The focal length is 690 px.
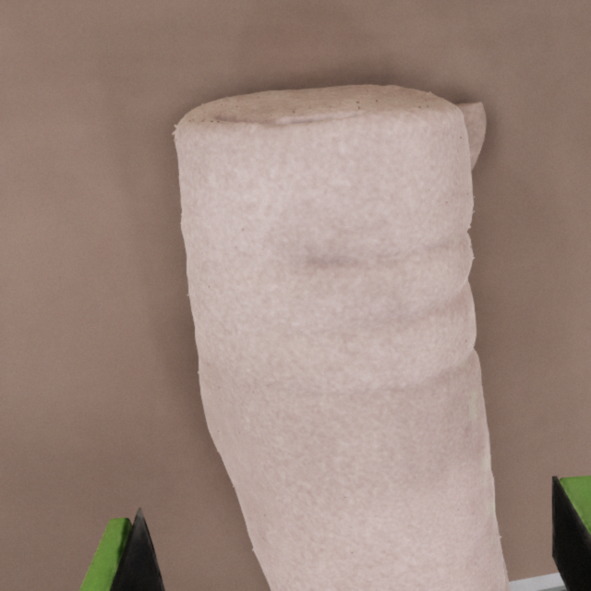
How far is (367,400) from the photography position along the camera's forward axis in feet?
0.628

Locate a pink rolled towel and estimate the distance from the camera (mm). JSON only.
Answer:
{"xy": [320, 314], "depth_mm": 182}

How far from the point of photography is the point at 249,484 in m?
0.222

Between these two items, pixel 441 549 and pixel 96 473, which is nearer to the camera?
pixel 441 549

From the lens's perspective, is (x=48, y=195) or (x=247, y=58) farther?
(x=48, y=195)

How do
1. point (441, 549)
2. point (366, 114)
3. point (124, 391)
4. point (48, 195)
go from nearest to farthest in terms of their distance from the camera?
point (366, 114)
point (441, 549)
point (48, 195)
point (124, 391)

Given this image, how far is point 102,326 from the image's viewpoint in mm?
271

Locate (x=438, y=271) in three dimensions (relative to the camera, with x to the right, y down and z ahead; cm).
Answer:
(3.7, -0.6, 17.9)

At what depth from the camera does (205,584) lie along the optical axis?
1.034 feet

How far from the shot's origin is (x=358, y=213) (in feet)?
0.556

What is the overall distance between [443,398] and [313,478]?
0.149ft

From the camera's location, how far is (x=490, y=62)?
0.746 ft

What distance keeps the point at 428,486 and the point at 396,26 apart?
145mm

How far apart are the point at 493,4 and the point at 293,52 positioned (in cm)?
6.6

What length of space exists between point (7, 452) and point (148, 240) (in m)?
0.117

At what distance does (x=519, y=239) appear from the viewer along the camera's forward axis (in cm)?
24.8

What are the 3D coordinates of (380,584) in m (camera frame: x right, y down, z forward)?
(0.026, 0.089, 0.212)

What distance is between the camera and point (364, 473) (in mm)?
199
